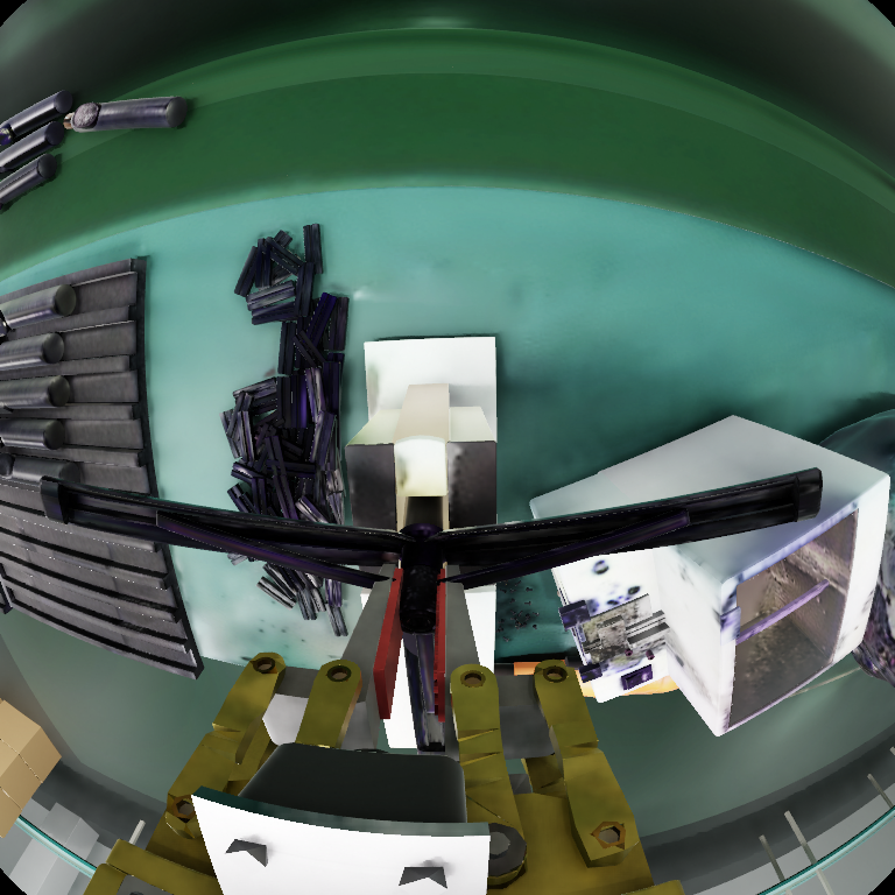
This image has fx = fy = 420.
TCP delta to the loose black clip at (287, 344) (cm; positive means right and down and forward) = [-9.3, -9.4, 12.8]
